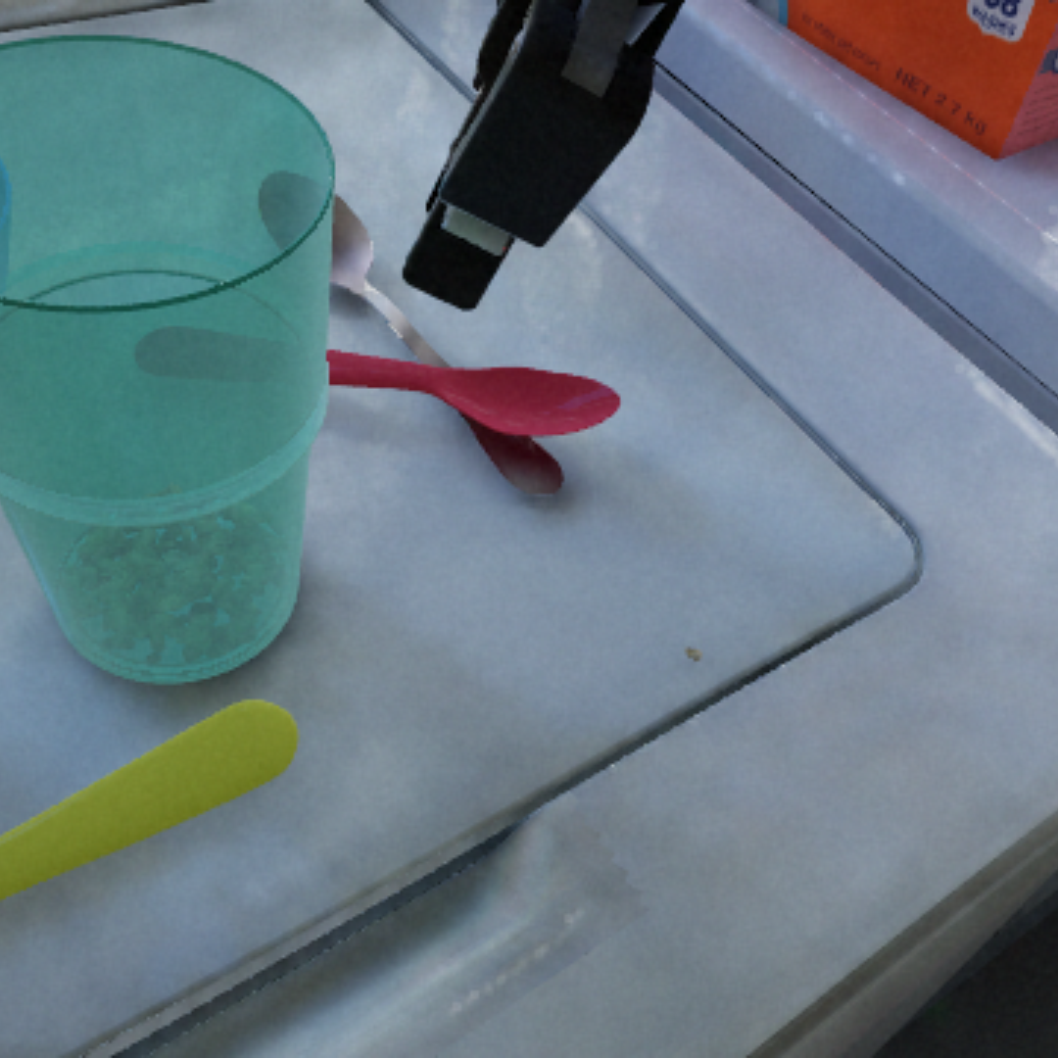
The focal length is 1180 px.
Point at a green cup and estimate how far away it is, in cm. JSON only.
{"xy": [63, 274], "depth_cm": 28.4}
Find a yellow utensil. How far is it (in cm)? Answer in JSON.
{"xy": [119, 815], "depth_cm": 28.6}
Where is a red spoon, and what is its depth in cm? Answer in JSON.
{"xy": [524, 401], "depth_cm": 39.7}
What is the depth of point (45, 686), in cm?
31.0
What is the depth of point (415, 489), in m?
0.374
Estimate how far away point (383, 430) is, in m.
0.387
